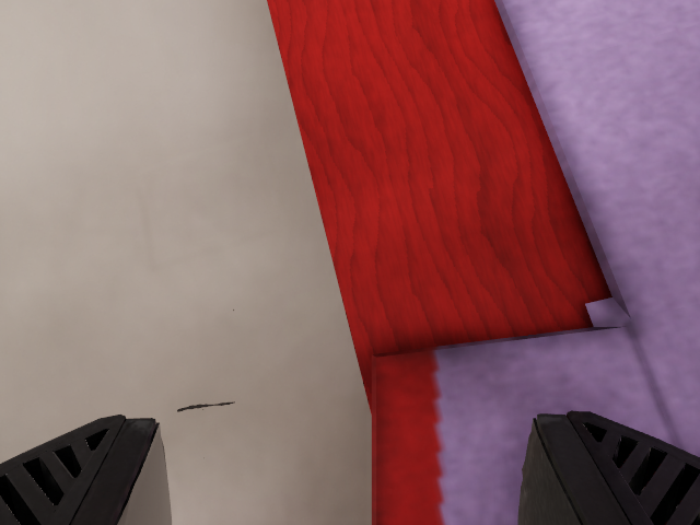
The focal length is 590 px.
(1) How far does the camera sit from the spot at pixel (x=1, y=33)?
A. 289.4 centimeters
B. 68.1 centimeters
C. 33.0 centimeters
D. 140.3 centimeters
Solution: C
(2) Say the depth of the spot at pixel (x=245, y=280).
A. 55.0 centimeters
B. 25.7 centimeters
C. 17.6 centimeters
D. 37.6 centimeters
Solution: B
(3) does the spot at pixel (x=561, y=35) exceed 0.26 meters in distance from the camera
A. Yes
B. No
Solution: B
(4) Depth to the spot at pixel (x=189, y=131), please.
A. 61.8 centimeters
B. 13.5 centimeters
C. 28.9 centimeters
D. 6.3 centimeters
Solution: C
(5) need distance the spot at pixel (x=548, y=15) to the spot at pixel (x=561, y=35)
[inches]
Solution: 0.3 inches.
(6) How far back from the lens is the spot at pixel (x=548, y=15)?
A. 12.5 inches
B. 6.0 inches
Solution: B
